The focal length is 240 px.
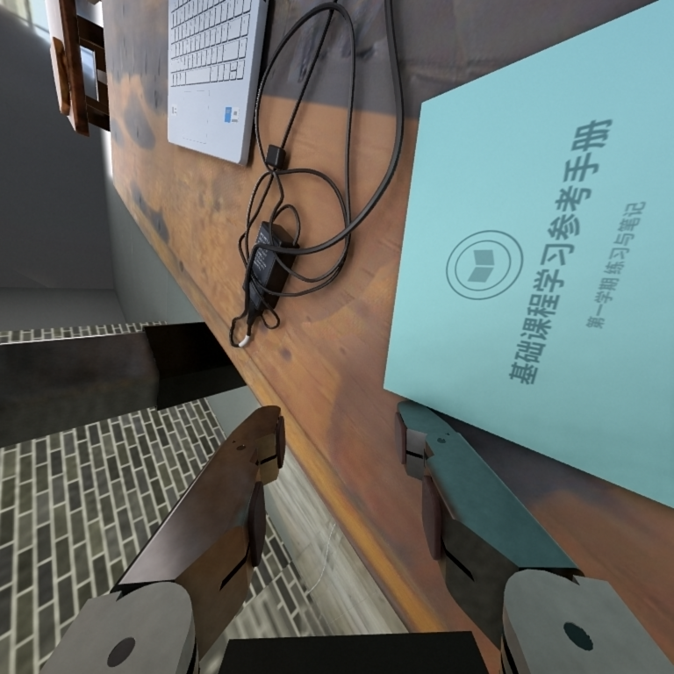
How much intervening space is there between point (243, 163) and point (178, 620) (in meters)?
0.401

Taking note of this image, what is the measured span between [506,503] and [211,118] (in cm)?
51.8

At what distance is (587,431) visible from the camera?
0.125 metres

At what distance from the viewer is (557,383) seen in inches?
5.13

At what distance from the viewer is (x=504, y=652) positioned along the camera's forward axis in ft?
0.205

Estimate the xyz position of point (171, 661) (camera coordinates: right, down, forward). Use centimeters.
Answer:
(-3.8, 7.4, 5.4)

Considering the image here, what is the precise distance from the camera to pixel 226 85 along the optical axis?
30.5 cm

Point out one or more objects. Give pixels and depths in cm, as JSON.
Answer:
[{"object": "silver laptop", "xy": [211, 77], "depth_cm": 32.7}]

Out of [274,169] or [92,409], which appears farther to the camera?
[92,409]

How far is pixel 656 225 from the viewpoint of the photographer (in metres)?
0.102

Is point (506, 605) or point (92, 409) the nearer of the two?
point (506, 605)

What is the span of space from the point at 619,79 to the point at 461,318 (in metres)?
0.121

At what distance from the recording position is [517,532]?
8.1 cm

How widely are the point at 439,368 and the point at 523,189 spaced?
11.6 cm

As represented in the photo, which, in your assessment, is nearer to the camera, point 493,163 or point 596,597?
point 596,597

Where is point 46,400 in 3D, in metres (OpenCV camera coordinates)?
(-0.437, 0.096, 0.358)

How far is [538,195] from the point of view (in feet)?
0.414

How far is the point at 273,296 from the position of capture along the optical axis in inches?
11.57
